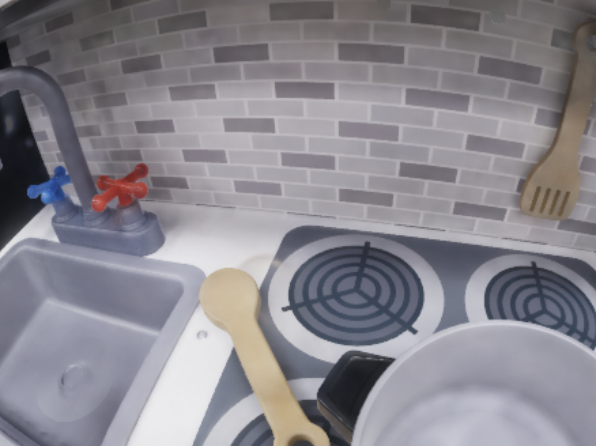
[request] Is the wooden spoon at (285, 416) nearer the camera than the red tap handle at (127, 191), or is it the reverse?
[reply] Closer: the wooden spoon
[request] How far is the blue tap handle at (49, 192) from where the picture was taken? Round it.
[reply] 27 centimeters.
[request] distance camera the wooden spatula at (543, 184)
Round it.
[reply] 22 centimeters or so.
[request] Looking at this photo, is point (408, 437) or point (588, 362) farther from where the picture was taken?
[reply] Point (408, 437) is the farther one.
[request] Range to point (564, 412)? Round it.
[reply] Looks like 13 centimeters.
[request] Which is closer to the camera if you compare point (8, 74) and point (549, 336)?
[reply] I'd say point (549, 336).
